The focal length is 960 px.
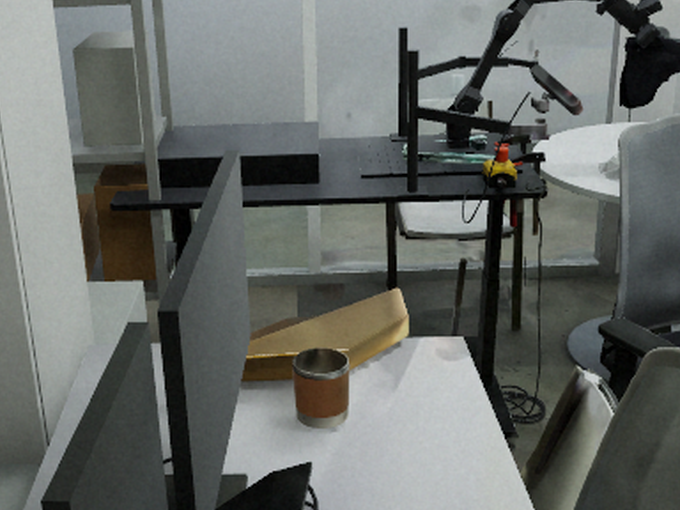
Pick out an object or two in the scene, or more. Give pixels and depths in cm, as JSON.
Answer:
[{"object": "black cloth", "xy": [656, 61], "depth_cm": 279.1}]

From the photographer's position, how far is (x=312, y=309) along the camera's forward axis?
384.0 cm

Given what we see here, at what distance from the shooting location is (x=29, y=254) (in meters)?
1.584

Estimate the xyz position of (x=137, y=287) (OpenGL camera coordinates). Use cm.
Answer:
(-50.7, -8.2, -236.5)

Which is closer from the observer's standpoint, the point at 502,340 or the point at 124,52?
the point at 124,52

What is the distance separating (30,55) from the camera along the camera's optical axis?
1.631m

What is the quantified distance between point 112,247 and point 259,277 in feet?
4.358

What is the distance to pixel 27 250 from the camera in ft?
5.165

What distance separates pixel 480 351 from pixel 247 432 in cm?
156.6

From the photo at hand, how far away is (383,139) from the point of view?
3110 millimetres

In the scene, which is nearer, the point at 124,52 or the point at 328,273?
the point at 124,52

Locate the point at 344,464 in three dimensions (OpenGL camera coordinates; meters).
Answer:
(0.006, -0.344, -1.586)

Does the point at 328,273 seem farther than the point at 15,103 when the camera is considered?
Yes

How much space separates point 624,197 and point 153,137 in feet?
4.031

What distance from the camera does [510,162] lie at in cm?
265.4

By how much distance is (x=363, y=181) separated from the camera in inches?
106.78

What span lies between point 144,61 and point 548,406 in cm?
168.5

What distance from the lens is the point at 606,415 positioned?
169.9 cm
